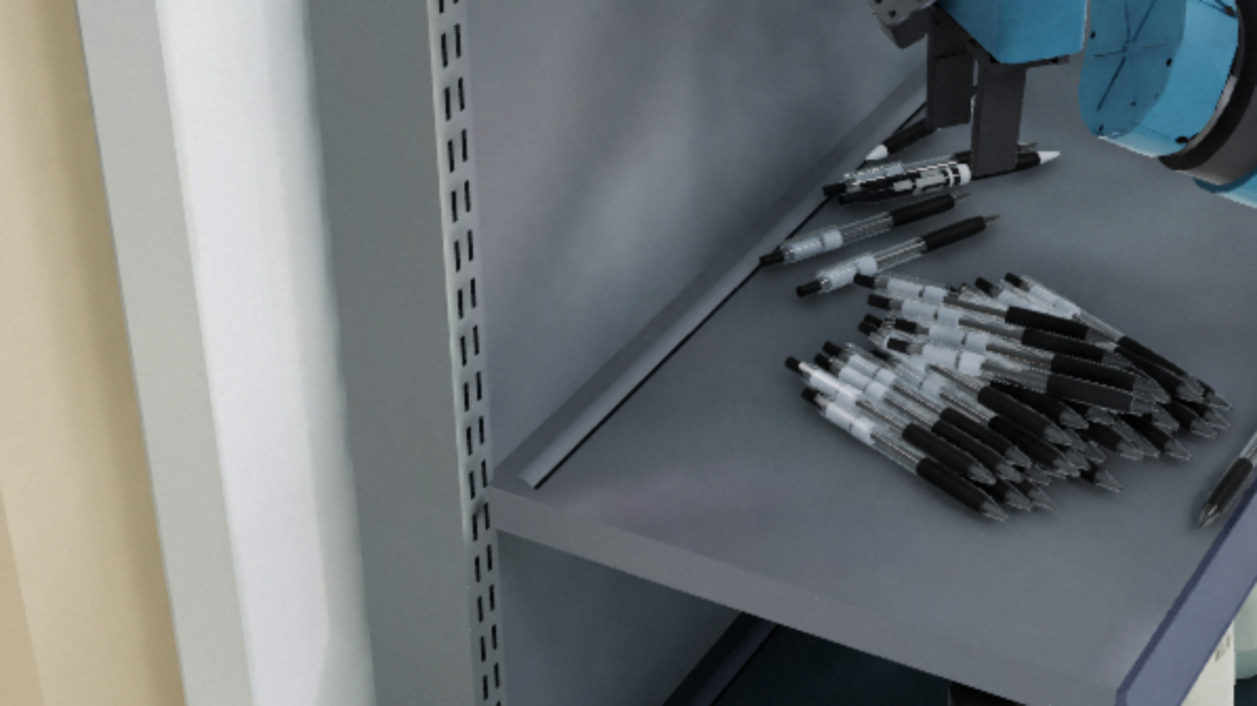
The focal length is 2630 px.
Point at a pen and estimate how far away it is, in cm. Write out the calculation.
Position in the image: (1091, 389)
Opposite edges: (887, 342), (1159, 410)
Apparent size = sqrt((1159 - 887)**2 + (410 - 342)**2) = 280 px
Actual size ~ 14.1 cm
Distance from the camera = focal length * actual size / apparent size = 2630 * 14.1 / 280 = 132.4 cm
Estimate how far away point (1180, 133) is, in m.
1.02
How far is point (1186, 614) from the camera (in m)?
1.22
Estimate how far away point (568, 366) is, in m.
1.31
